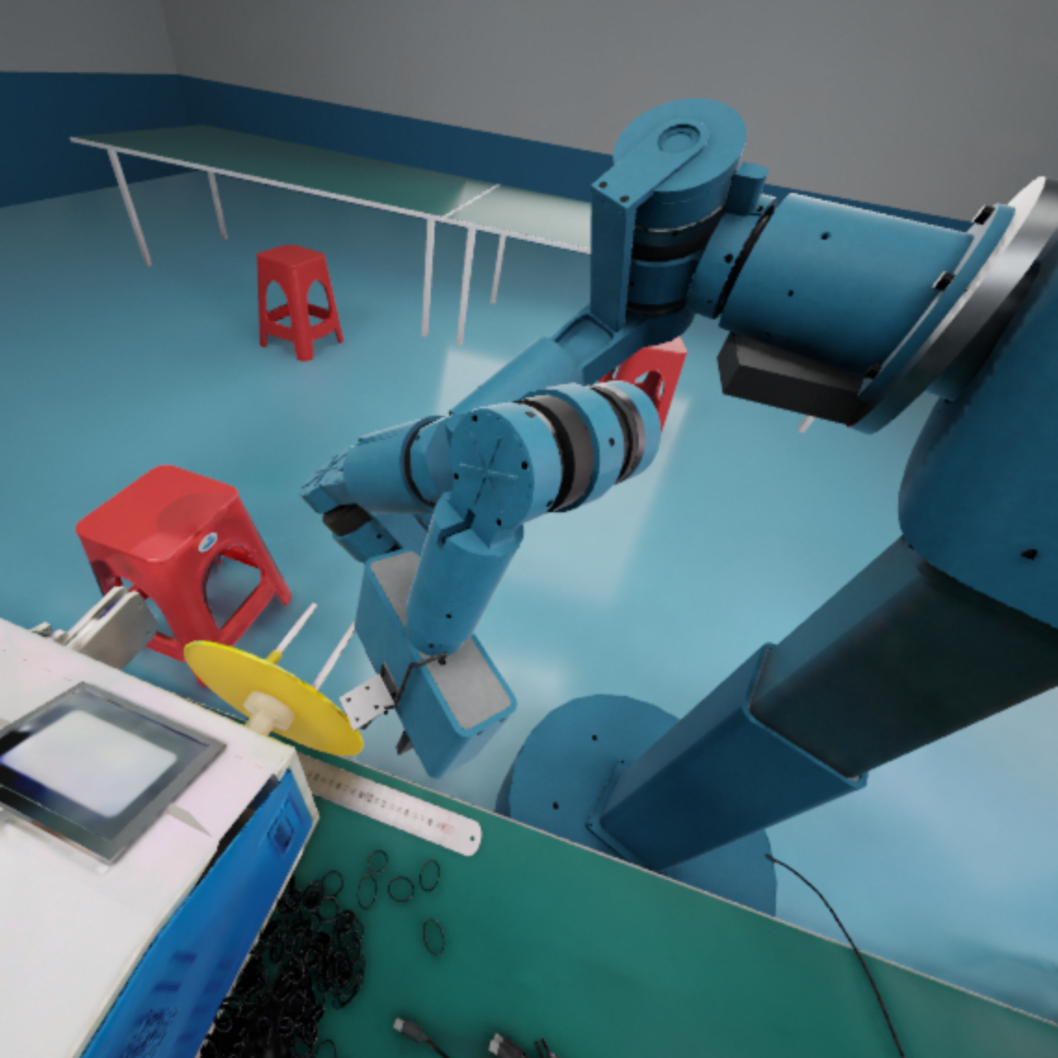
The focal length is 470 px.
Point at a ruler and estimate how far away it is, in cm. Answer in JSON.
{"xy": [316, 774], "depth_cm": 58.3}
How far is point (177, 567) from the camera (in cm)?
111.4
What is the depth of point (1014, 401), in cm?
29.4
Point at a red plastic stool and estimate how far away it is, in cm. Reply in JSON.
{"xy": [169, 502], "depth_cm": 120.4}
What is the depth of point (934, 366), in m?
0.305
